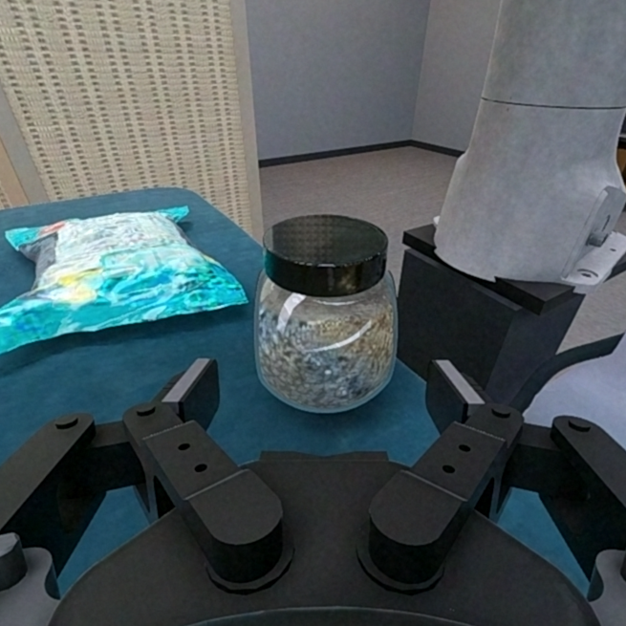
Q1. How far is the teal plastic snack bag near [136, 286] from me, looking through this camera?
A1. 11.1 inches

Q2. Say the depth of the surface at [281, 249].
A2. 6.9 inches

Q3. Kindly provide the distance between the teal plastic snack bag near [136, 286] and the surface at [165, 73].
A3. 28.1 inches

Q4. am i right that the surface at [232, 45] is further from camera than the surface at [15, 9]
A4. yes

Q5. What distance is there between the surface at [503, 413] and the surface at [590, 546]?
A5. 1.3 inches

